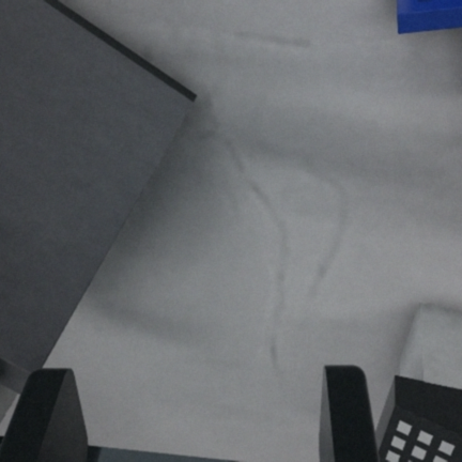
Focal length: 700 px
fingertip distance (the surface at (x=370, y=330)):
18 centimetres
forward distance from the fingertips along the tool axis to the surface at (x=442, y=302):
13 centimetres
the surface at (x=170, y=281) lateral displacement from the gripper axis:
left 3 centimetres
